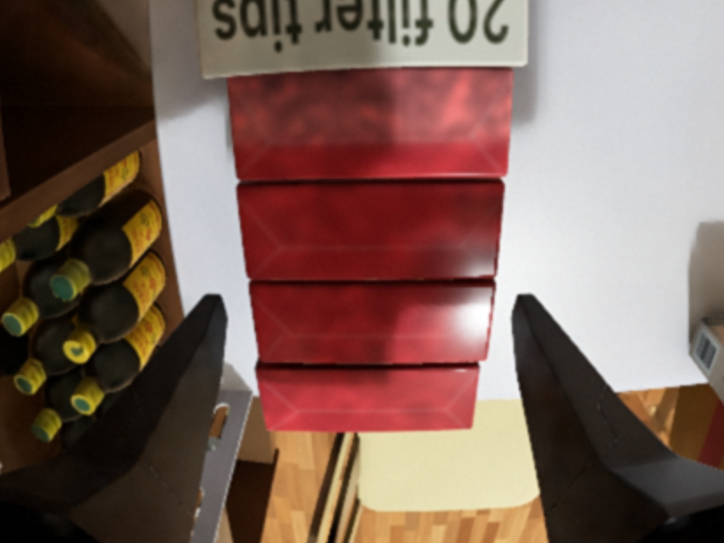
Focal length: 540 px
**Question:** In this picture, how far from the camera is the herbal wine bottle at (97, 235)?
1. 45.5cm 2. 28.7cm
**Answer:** 1

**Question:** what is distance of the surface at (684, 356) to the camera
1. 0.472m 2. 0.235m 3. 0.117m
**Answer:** 2

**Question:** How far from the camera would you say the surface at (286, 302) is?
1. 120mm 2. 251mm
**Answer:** 1

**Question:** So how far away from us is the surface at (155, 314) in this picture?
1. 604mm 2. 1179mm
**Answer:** 1

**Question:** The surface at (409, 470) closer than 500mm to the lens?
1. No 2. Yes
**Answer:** 1

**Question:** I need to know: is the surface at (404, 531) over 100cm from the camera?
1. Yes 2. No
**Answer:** 1

